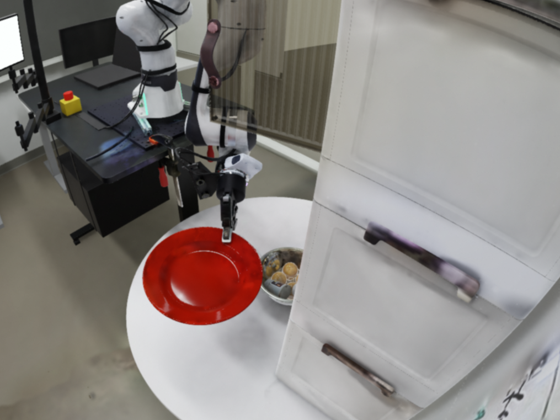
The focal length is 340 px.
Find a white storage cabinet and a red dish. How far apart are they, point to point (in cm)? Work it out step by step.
White storage cabinet: pixel (392, 281), depth ~ 38.0 cm
Red dish: pixel (182, 264), depth ~ 75.5 cm
Difference across the image ~ 33.2 cm
Depth difference = 75.5 - 38.0 = 37.5 cm
Straight-line distance = sqrt(difference across the image**2 + depth difference**2) = sqrt(33.2**2 + 37.5**2) = 50.1 cm
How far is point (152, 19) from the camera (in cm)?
82.9
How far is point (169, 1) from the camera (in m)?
0.76
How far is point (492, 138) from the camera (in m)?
0.23
